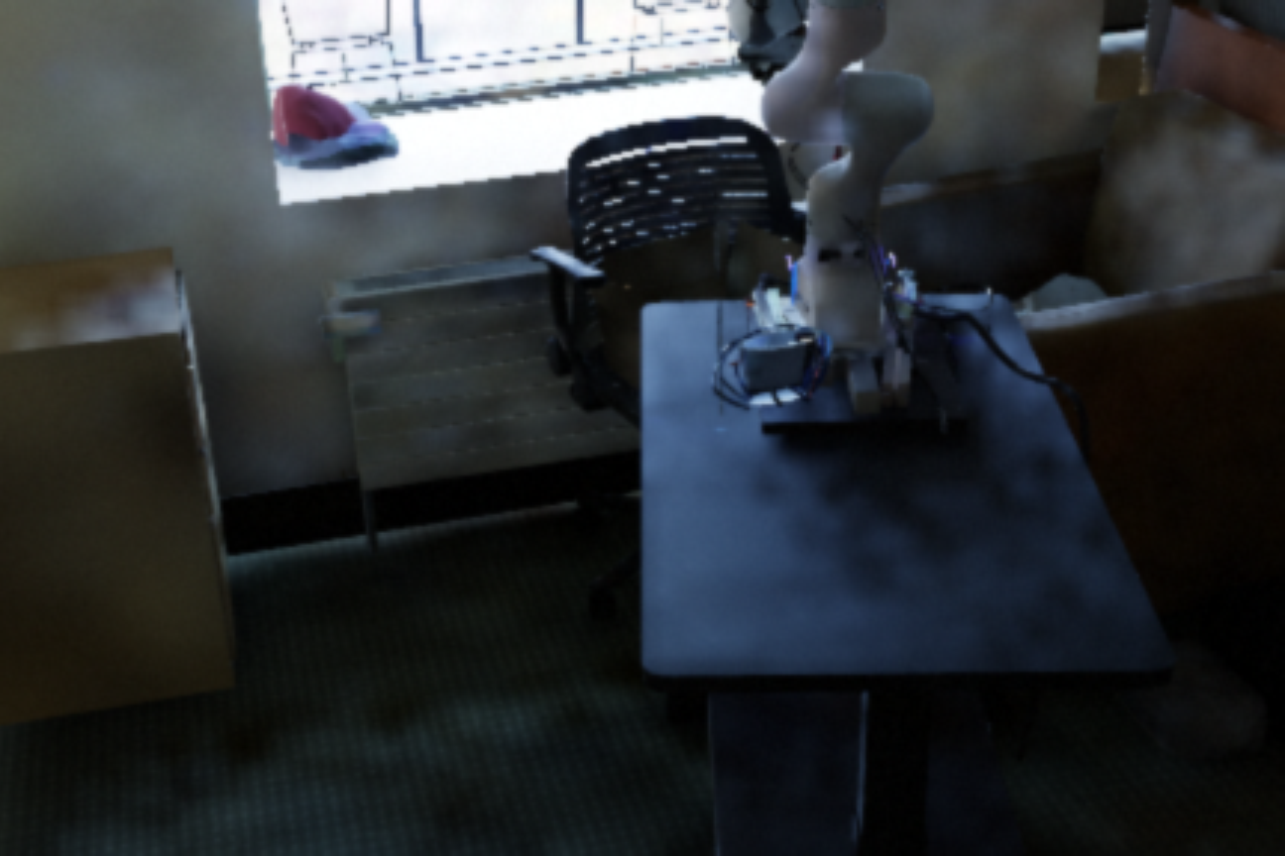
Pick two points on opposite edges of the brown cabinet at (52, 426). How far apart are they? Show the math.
Actual span ≈ 84.2 cm
Edge pixels: (27, 264), (98, 710)
Apparent span = √((98 - 27)² + (710 - 264)²) = 452 px
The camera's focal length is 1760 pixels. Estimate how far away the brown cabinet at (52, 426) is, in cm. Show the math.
Distance from the camera = focal length · actual span / apparent span = 1760 · 84.2 / 452 = 327.9 cm
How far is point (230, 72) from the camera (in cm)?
332.5
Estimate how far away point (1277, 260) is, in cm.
314.2
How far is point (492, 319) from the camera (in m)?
3.540
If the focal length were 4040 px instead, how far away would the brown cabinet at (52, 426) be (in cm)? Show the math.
Distance from the camera = focal length · actual span / apparent span = 4040 · 84.2 / 452 = 752.6 cm
